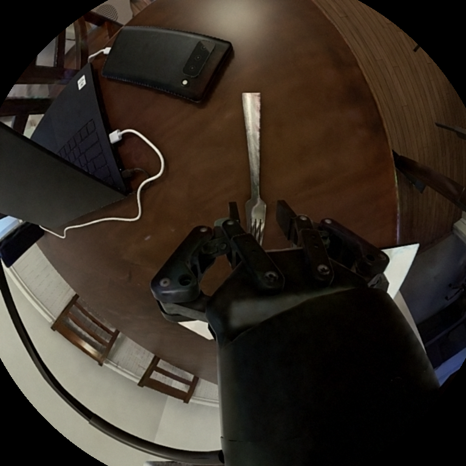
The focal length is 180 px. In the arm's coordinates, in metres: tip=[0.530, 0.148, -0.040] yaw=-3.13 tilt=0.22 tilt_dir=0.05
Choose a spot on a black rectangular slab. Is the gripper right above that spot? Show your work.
Black rectangular slab: pixel (196, 65)
Where the gripper would land: (256, 194)
Gap right in the image ≈ -0.060 m
Gap up in the image ≈ 0.152 m
Image right, in the arm's axes = (cos(yaw), sin(yaw)) = (cos(-3.13), sin(-3.13)) = (-1.000, -0.012)
Image up, in the arm's axes = (-sin(yaw), cos(yaw)) = (0.012, -1.000)
Move = gap right × image right + gap up × image up = -0.060 × (-1.000, -0.012) + 0.152 × (0.012, -1.000) = (0.062, -0.151) m
New position = tip + move = (0.530, 0.148) + (0.062, -0.151) = (0.592, -0.003) m
Distance to move = √(0.062² + (-0.151)²) = 0.163 m
Lined up (within 0.02 m)? 0.163 ≥ 0.02, so no
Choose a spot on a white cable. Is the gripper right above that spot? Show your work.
White cable: pixel (162, 158)
Where the gripper would land: (256, 194)
Gap right in the image ≈ -0.113 m
Gap up in the image ≈ 0.047 m
Image right, in the arm's axes = (cos(yaw), sin(yaw)) = (cos(-3.13), sin(-3.13)) = (-1.000, -0.012)
Image up, in the arm's axes = (-sin(yaw), cos(yaw)) = (0.012, -1.000)
Move = gap right × image right + gap up × image up = -0.113 × (-1.000, -0.012) + 0.047 × (0.012, -1.000) = (0.114, -0.046) m
New position = tip + move = (0.530, 0.148) + (0.114, -0.046) = (0.644, 0.102) m
Distance to move = √(0.114² + (-0.046)²) = 0.123 m
Lined up (within 0.02 m)? 0.123 ≥ 0.02, so no
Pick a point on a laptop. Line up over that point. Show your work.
Laptop: pixel (62, 150)
Where the gripper would land: (256, 194)
Gap right in the image ≈ -0.321 m
Gap up in the image ≈ 0.103 m
Image right, in the arm's axes = (cos(yaw), sin(yaw)) = (cos(-3.13), sin(-3.13)) = (-1.000, -0.012)
Image up, in the arm's axes = (-sin(yaw), cos(yaw)) = (0.012, -1.000)
Move = gap right × image right + gap up × image up = -0.321 × (-1.000, -0.012) + 0.103 × (0.012, -1.000) = (0.322, -0.099) m
New position = tip + move = (0.530, 0.148) + (0.322, -0.099) = (0.852, 0.049) m
Distance to move = √(0.322² + (-0.099)²) = 0.337 m
Already lined up (within 0.02 m)? 0.337 ≥ 0.02, so no
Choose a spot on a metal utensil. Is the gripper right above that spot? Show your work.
Metal utensil: pixel (251, 111)
Where the gripper would land: (256, 194)
Gap right in the image ≈ -0.006 m
Gap up in the image ≈ 0.093 m
Image right, in the arm's axes = (cos(yaw), sin(yaw)) = (cos(-3.13), sin(-3.13)) = (-1.000, -0.012)
Image up, in the arm's axes = (-sin(yaw), cos(yaw)) = (0.012, -1.000)
Move = gap right × image right + gap up × image up = -0.006 × (-1.000, -0.012) + 0.093 × (0.012, -1.000) = (0.007, -0.093) m
New position = tip + move = (0.530, 0.148) + (0.007, -0.093) = (0.537, 0.055) m
Distance to move = √(0.007² + (-0.093)²) = 0.093 m
Lined up (within 0.02 m)? 0.093 ≥ 0.02, so no
